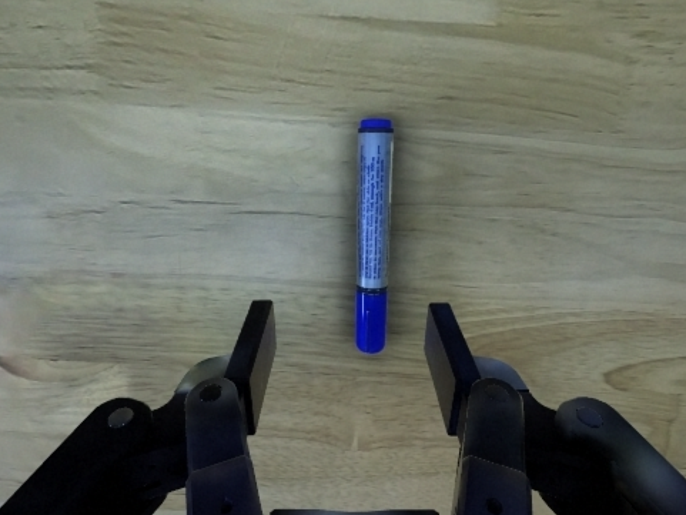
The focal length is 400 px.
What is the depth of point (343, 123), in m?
0.220
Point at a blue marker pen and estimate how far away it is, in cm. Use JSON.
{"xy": [368, 150], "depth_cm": 20.4}
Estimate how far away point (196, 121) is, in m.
0.220
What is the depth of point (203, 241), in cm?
23.2
